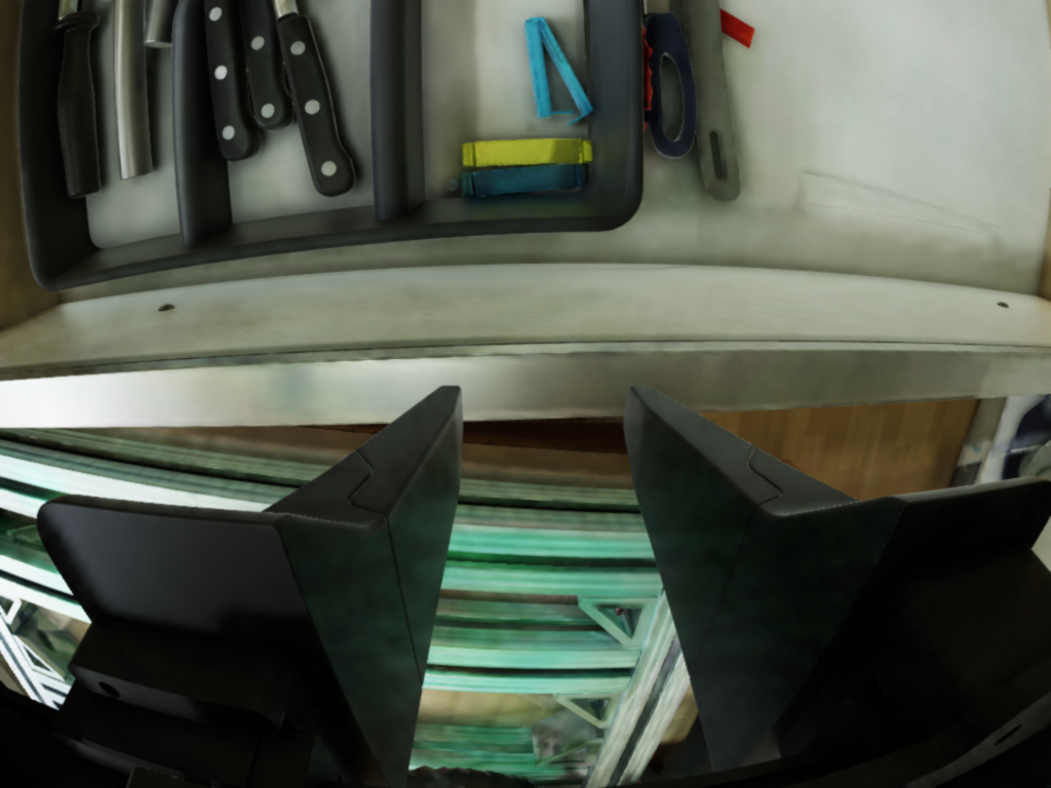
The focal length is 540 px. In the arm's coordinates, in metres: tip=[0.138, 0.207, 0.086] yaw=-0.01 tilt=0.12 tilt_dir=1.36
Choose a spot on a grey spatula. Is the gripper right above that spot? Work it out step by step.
Grey spatula: at (706, 63)
Spot straight below the gripper: (531, 352)
Gap right in the picture ≈ 0.105 m
Gap up in the picture ≈ 0.121 m
Picture right, in the arm's axes = (cos(yaw), sin(yaw)) = (cos(-0.01), sin(-0.01)) = (1.000, -0.010)
Picture up, in the arm's axes = (-sin(yaw), cos(yaw)) = (0.010, 1.000)
Move = gap right * picture right + gap up * picture up = 0.105 * (1.000, -0.010) + 0.121 * (0.010, 1.000) = (0.106, 0.120) m
New position = tip + move = (0.138, 0.207) + (0.106, 0.120) = (0.244, 0.327) m
Length of the move = sqrt(0.106^2 + 0.120^2) = 0.160 m
Lined up (within 0.02 m)? 0.160 >= 0.02, so no
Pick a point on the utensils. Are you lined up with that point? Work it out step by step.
Utensils: at (333, 182)
Spot straight below the gripper: (531, 352)
Gap right in the picture ≈ -0.089 m
Gap up in the picture ≈ 0.049 m
Picture right, in the arm's axes = (cos(yaw), sin(yaw)) = (cos(-0.01), sin(-0.01)) = (1.000, -0.010)
Picture up, in the arm's axes = (-sin(yaw), cos(yaw)) = (0.010, 1.000)
Move = gap right * picture right + gap up * picture up = -0.089 * (1.000, -0.010) + 0.049 * (0.010, 1.000) = (-0.089, 0.050) m
New position = tip + move = (0.138, 0.207) + (-0.089, 0.050) = (0.049, 0.257) m
Length of the move = sqrt((-0.089)^2 + 0.050^2) = 0.102 m
Lined up (within 0.02 m)? 0.102 >= 0.02, so no
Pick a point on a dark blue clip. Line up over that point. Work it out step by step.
Dark blue clip: at (546, 182)
Spot straight below the gripper: (531, 352)
Gap right in the picture ≈ 0.017 m
Gap up in the picture ≈ 0.046 m
Picture right, in the arm's axes = (cos(yaw), sin(yaw)) = (cos(-0.01), sin(-0.01)) = (1.000, -0.010)
Picture up, in the arm's axes = (-sin(yaw), cos(yaw)) = (0.010, 1.000)
Move = gap right * picture right + gap up * picture up = 0.017 * (1.000, -0.010) + 0.046 * (0.010, 1.000) = (0.017, 0.046) m
New position = tip + move = (0.138, 0.207) + (0.017, 0.046) = (0.155, 0.253) m
Length of the move = sqrt(0.017^2 + 0.046^2) = 0.049 m
Lined up before moving (within 0.02 m)? 0.049 >= 0.02, so no
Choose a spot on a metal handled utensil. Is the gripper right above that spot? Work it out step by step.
Metal handled utensil: at (141, 164)
Spot straight below the gripper: (531, 352)
Gap right in the picture ≈ -0.206 m
Gap up in the picture ≈ 0.072 m
Picture right, in the arm's axes = (cos(yaw), sin(yaw)) = (cos(-0.01), sin(-0.01)) = (1.000, -0.010)
Picture up, in the arm's axes = (-sin(yaw), cos(yaw)) = (0.010, 1.000)
Move = gap right * picture right + gap up * picture up = -0.206 * (1.000, -0.010) + 0.072 * (0.010, 1.000) = (-0.205, 0.074) m
New position = tip + move = (0.138, 0.207) + (-0.205, 0.074) = (-0.067, 0.281) m
Length of the move = sqrt((-0.205)^2 + 0.074^2) = 0.218 m
Lined up (within 0.02 m)? 0.218 >= 0.02, so no
